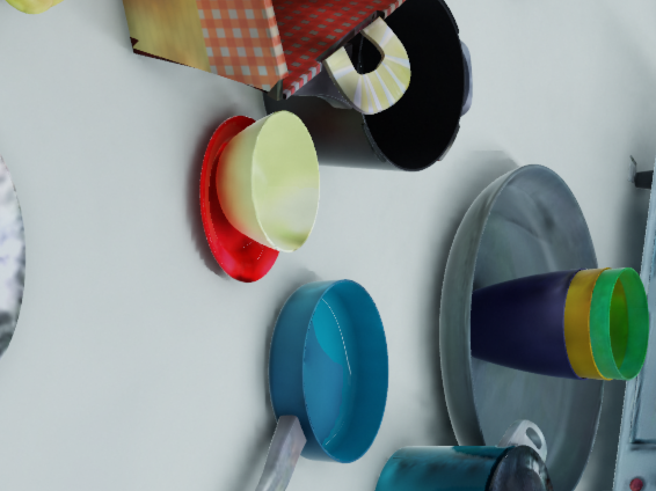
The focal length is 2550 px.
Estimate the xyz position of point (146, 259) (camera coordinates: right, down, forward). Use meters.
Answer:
(-0.101, 0.008, 1.418)

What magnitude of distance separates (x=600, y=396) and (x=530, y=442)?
0.240 metres

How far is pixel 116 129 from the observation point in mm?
1393

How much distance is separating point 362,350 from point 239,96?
20.2cm

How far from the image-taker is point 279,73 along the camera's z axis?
1.347 meters

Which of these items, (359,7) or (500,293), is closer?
(359,7)

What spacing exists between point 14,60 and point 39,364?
0.516 feet

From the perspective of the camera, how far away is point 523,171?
181.9cm

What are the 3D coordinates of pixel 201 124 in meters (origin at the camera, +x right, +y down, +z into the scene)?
(-0.073, -0.070, 1.473)

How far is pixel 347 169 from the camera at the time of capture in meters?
1.635

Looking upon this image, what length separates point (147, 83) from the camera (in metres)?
1.422

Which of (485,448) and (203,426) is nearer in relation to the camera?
(203,426)

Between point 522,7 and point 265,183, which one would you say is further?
point 522,7

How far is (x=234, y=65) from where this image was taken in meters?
1.364

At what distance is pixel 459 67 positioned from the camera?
5.173 ft

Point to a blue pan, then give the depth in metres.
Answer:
(337,390), 1.613 metres

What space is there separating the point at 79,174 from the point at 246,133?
0.135 metres

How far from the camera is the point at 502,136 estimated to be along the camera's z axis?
1.855m
